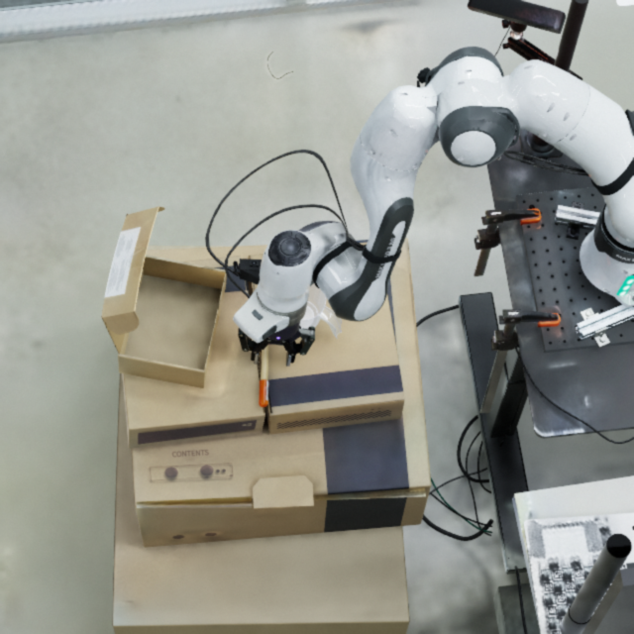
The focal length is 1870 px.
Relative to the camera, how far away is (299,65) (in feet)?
14.60

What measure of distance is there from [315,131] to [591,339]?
1.28 metres

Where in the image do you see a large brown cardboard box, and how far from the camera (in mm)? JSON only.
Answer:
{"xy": [331, 484], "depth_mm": 3416}

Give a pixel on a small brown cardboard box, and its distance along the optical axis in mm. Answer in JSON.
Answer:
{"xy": [153, 313], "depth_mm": 3403}

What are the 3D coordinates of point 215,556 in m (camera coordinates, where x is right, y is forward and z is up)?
(-0.196, 3.622, -0.463)

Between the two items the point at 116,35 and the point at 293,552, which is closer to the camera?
the point at 293,552

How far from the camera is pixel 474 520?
398.5cm

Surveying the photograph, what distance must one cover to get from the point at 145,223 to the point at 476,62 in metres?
0.64

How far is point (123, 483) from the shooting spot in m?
3.67

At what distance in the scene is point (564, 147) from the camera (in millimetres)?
2919

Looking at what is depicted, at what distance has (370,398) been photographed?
3365 millimetres

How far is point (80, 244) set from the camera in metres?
4.25

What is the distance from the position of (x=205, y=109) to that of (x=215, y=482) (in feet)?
4.16

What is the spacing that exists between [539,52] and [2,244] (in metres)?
1.47

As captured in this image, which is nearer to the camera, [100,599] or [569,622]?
[569,622]

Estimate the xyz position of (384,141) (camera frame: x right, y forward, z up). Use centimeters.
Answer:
(10.6, 292.7, 27.5)

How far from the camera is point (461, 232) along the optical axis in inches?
168.76

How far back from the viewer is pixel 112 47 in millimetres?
4458

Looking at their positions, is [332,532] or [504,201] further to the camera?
[332,532]
